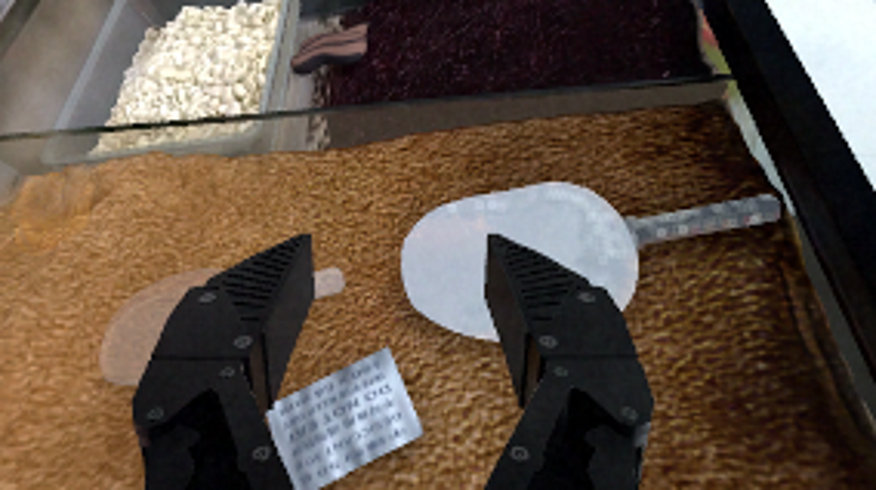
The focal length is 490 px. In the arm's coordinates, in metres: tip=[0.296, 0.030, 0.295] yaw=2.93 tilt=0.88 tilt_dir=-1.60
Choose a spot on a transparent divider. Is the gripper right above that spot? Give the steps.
Transparent divider: at (263, 140)
Spot straight below the gripper: (461, 365)
Gap right in the image ≈ -0.186 m
Gap up in the image ≈ 0.225 m
Image right, in the arm's axes = (cos(yaw), sin(yaw)) = (cos(2.93), sin(2.93)) = (-0.978, 0.210)
Image up, in the arm's axes = (-sin(yaw), cos(yaw)) = (-0.210, -0.978)
Move = gap right * image right + gap up * image up = -0.186 * (-0.978, 0.210) + 0.225 * (-0.210, -0.978) = (0.135, -0.259) m
Target = tip + move = (0.296, 0.030) + (0.135, -0.259) = (0.431, -0.229) m
Length of the move = sqrt(0.135^2 + (-0.259)^2) = 0.292 m
Lined up (within 0.02 m)? 0.292 >= 0.02, so no
